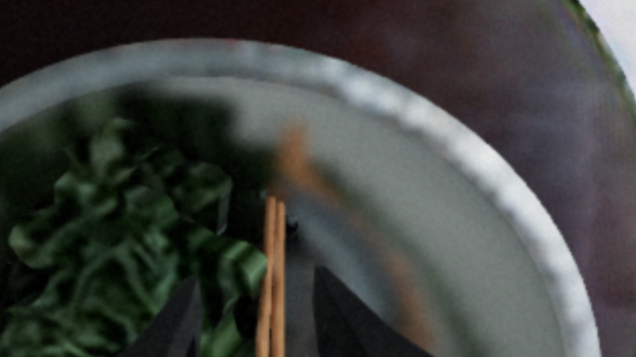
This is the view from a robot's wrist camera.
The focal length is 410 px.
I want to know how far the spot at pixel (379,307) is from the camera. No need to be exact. The spot at pixel (379,307) sits about 18 centimeters away.
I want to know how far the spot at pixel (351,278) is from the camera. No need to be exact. The spot at pixel (351,278) sits about 18 centimeters away.
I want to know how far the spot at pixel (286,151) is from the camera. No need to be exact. The spot at pixel (286,151) sits about 15 centimeters away.
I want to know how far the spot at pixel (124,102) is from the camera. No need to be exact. The spot at pixel (124,102) sits about 11 centimeters away.
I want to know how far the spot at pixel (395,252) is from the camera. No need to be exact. The spot at pixel (395,252) sits about 17 centimeters away.
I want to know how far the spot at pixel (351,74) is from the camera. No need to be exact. The spot at pixel (351,74) sits about 10 centimeters away.
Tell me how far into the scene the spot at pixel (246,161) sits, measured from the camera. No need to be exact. Approximately 15 centimeters.
